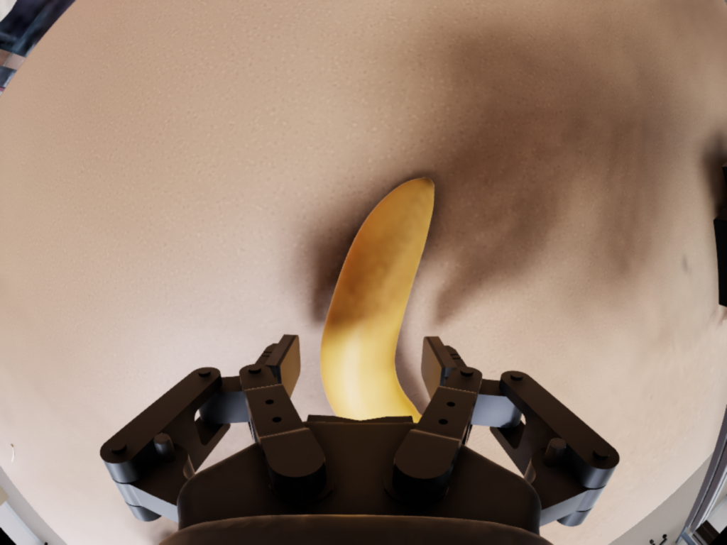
**Not the pixel distance, the real one: how far is the banana at <368, 358> from the spot at <139, 388>?
A. 18.3 cm
B. 11.1 cm**
A.

**How far is the banana at <368, 358> from me, looking through this camera?
A. 14.6 cm
B. 28.7 cm**
A.

**If I'm looking through this camera, how far away is the spot at <77, 151>?
A. 15.6 cm
B. 8.8 cm**
A.

**Need the farther of the spot at <551, 182> and the spot at <272, 349> from the camera.
A. the spot at <272, 349>
B. the spot at <551, 182>**
B.

